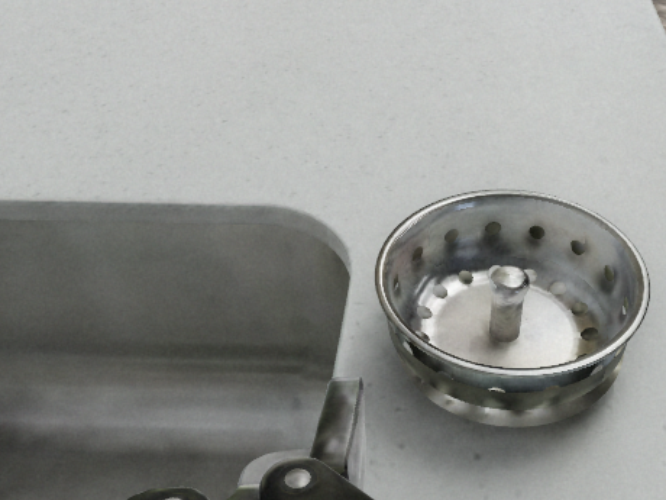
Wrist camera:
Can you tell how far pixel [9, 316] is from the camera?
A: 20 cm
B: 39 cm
B
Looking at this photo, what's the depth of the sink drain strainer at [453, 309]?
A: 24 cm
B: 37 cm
A
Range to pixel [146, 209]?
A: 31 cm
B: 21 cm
A
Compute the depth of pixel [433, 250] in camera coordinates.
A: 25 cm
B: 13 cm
A
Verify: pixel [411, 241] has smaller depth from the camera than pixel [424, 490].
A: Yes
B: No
B
